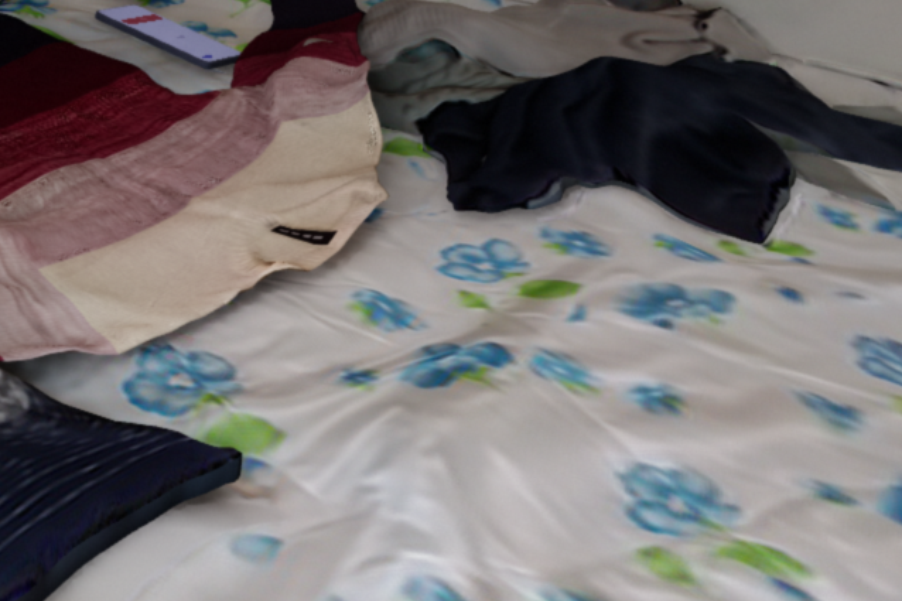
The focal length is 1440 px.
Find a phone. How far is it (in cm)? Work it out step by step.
Pixel: (215, 55)
Edge pixels: (107, 8), (230, 64)
Span in pixels = √((230 − 107)² + (64 − 8)²) = 135 px
Real span ≈ 15.9 cm
Distance from the camera = focal length × real span ÷ span in pixels = 1440 × 15.9 ÷ 135 = 169.6 cm
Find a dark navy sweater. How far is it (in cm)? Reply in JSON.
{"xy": [734, 129], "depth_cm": 158.3}
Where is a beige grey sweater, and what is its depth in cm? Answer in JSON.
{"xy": [645, 0], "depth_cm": 196.8}
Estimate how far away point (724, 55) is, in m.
1.863
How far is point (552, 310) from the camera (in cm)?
122.5
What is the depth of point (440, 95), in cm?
155.2
